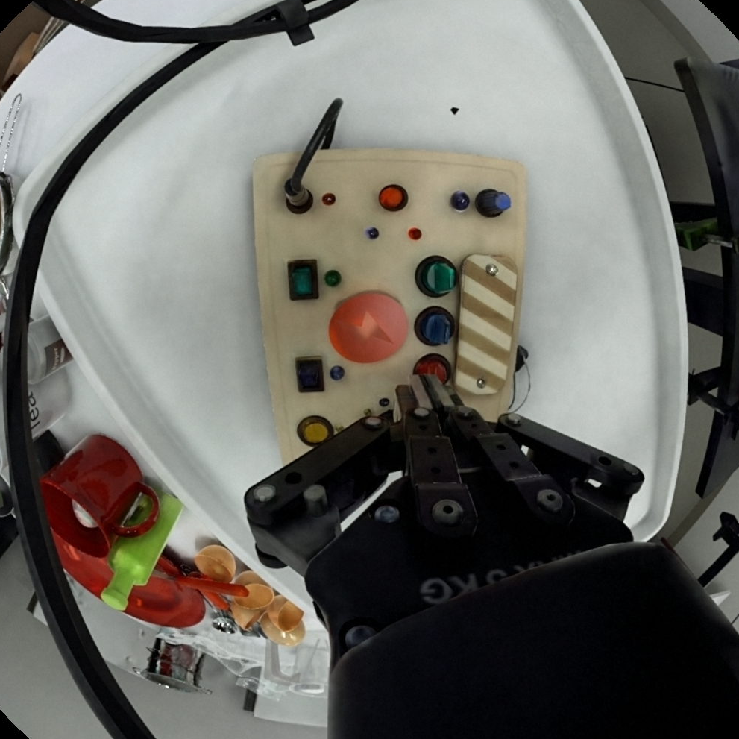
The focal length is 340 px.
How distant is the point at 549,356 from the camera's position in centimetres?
23.5

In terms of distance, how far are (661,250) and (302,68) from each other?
28.8 centimetres

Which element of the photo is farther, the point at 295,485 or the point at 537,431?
the point at 537,431

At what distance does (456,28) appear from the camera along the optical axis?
143 millimetres

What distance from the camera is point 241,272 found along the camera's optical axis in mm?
201

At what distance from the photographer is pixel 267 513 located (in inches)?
2.95

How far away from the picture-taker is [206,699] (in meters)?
0.569

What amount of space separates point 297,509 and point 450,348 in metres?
0.131

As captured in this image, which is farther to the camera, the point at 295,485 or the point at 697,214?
the point at 697,214

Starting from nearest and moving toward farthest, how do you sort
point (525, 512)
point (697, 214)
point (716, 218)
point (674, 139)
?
point (525, 512) < point (716, 218) < point (697, 214) < point (674, 139)

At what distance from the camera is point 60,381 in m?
0.210

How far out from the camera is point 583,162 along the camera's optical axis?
0.181 m

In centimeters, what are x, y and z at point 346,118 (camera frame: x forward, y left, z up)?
(16.9, 1.4, 15.2)

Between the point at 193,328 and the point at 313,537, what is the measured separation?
0.185 m

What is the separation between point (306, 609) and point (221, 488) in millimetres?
170

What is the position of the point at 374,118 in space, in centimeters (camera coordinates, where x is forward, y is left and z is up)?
(17.0, -0.4, 15.2)

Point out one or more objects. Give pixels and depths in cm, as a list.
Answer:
- clear plastic egg carton (242, 667): 36.9 cm
- green bottle (142, 559): 19.8 cm
- metal pot (180, 678): 30.6 cm
- red mug (90, 484): 19.4 cm

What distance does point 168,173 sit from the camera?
171 mm
